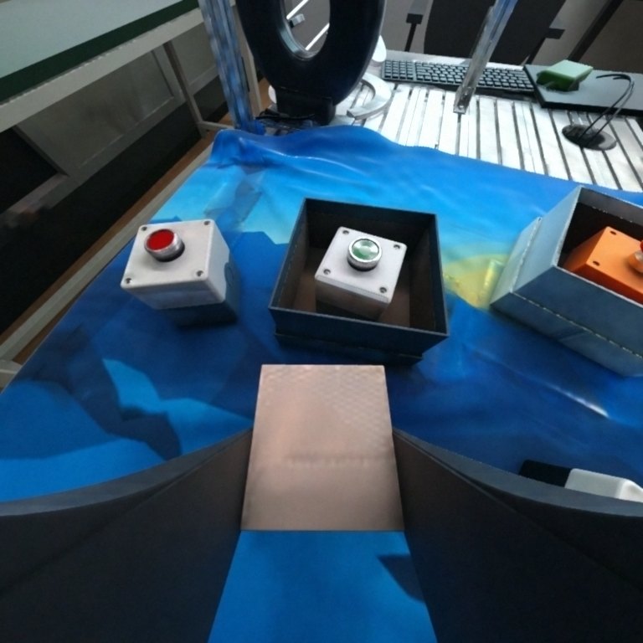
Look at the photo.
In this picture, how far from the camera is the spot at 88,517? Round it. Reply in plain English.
Around 3 cm.
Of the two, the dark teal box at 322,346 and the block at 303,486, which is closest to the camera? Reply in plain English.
Pretty sure it's the block.
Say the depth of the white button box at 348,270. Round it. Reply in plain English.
Maybe 19 cm.
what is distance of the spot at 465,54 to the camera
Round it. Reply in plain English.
It's 92 cm away.
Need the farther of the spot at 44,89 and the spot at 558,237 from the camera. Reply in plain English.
It's the spot at 44,89.
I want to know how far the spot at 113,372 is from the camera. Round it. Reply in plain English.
It's about 22 cm away.
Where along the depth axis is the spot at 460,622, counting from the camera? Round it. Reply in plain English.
It's about 5 cm away.
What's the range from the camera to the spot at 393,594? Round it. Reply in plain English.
16 cm or so.
